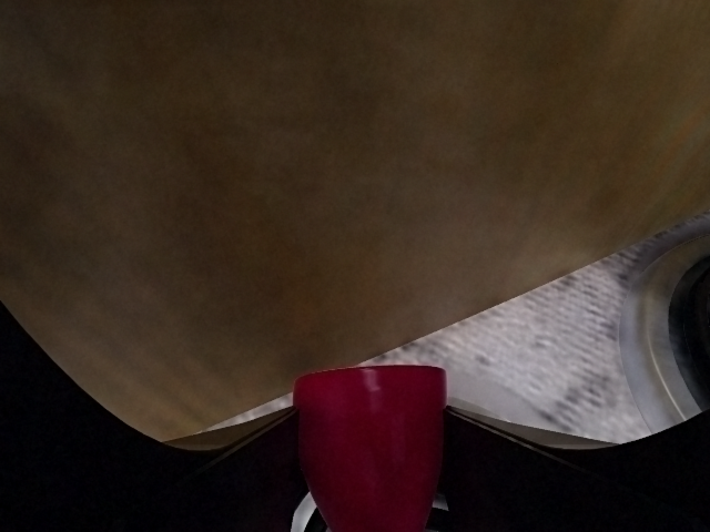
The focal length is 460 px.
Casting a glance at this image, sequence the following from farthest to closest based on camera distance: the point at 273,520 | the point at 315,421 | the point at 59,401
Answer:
the point at 315,421
the point at 273,520
the point at 59,401

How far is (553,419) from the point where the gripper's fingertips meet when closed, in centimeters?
7.4

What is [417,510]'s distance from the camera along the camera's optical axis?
103 mm

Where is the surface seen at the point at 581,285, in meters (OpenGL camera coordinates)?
(0.093, -0.008, -0.190)

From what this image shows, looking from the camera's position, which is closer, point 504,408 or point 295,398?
point 295,398

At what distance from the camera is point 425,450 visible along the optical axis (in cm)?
10.5

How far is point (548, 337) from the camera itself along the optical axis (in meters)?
0.176

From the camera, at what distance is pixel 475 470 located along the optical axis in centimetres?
8.6

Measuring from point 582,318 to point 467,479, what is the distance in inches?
4.48

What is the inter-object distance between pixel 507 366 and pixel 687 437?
0.140 meters

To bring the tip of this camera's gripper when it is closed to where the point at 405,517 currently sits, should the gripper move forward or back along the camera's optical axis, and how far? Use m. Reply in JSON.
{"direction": "back", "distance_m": 0.021}

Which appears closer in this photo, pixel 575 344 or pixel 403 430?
pixel 403 430

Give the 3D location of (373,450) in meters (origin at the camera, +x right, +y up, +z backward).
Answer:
(0.004, -0.040, -0.101)

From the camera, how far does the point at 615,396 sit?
0.531ft

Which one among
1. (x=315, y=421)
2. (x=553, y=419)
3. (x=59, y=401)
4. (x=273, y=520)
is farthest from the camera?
(x=553, y=419)

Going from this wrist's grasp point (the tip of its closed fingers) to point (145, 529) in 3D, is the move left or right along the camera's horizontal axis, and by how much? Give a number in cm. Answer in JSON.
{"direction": "left", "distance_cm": 1.9}

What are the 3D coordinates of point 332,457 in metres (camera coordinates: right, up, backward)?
(-0.005, -0.043, -0.103)

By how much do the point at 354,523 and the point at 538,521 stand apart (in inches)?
2.14

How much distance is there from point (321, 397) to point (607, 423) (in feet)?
0.351

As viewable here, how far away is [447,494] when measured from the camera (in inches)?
4.25

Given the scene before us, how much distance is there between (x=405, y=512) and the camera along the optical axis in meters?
0.102

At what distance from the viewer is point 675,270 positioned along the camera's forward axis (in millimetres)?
178

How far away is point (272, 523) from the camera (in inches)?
3.30

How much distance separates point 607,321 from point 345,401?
125 millimetres

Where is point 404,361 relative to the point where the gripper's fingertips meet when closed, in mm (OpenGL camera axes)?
(15, 5, -48)

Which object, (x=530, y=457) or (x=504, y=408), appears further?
(x=504, y=408)

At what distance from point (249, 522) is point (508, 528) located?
0.039 m
